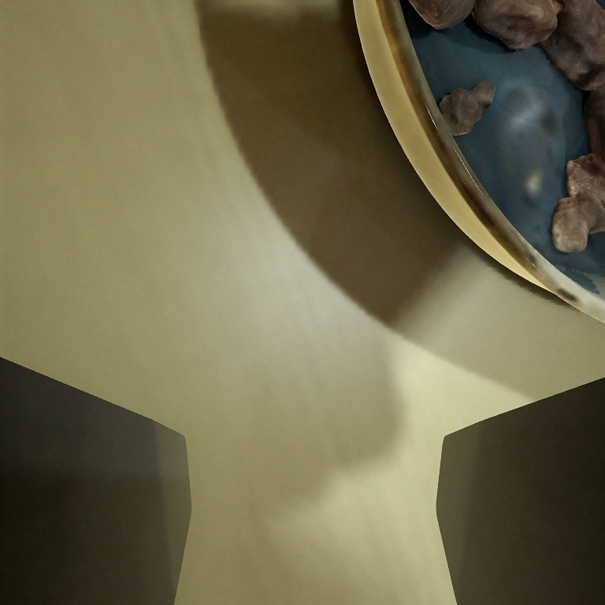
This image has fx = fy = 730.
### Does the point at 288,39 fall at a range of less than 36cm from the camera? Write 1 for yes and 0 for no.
1

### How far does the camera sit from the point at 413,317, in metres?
Close to 0.186m.

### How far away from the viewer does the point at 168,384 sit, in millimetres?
Looks like 150mm.

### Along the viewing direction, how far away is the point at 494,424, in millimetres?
It's 63mm away.

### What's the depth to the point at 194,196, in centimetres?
Close to 15.8cm.

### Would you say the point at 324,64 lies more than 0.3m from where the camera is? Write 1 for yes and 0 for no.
0

